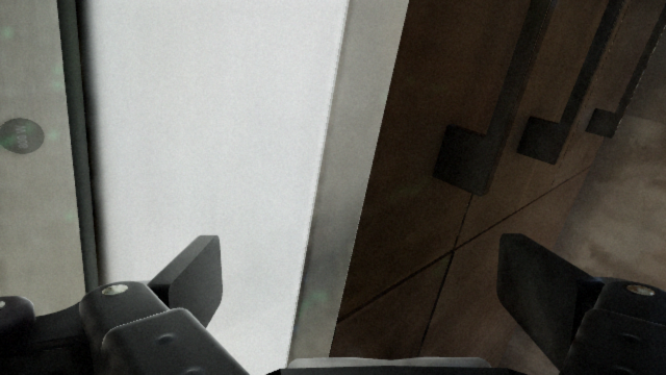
Is the surface at <57, 129> nearer the camera than the drawer at <649, 24>, or is it the reverse?
(A) the drawer at <649, 24>
(B) the surface at <57, 129>
B
Is the surface at <455, 299> nearer the camera than the surface at <81, 146>, or is it the reverse?
(A) the surface at <81, 146>
(B) the surface at <455, 299>
A
Is the surface at <356, 290> nearer the camera than the surface at <440, 227>, or is it the reverse?
(A) the surface at <356, 290>
(B) the surface at <440, 227>
A
What's the z-distance of the surface at <170, 52> from the camera?
(A) 0.219 m
(B) 0.450 m
(C) 0.106 m
(D) 0.052 m
A
